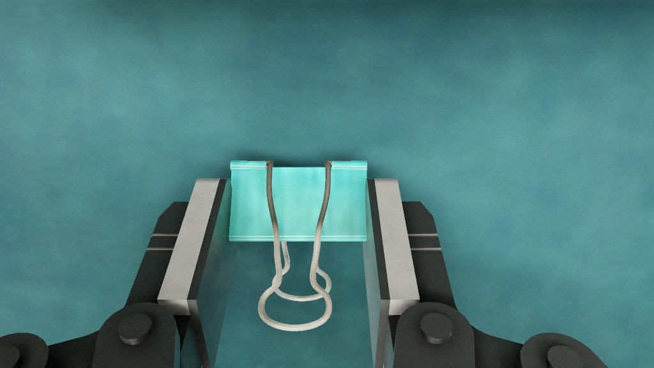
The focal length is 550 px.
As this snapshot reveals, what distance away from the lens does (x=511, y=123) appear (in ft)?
0.46

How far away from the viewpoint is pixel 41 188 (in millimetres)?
149

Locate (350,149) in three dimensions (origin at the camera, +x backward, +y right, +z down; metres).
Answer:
(-0.144, 0.006, -0.009)

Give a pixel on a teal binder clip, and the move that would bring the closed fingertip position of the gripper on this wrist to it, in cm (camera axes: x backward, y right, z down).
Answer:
(326, 197), offset (0.1, 0.6, -0.7)

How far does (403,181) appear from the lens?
5.80 inches

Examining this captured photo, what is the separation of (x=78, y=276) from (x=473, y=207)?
0.374ft

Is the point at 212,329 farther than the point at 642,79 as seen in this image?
No

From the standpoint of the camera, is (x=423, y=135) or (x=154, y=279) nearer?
(x=154, y=279)

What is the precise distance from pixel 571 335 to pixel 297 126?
0.342 feet

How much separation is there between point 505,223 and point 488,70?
43 mm

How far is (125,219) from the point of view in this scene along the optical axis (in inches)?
6.00

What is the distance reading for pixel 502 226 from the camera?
0.499ft

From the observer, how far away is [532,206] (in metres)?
0.15

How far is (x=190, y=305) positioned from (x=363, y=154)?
0.218ft

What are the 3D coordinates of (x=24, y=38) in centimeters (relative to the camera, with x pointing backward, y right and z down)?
(-13.4, -7.3, -3.5)

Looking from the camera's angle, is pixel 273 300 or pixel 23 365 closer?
pixel 23 365

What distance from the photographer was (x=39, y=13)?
0.432 ft

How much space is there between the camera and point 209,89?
13.8cm
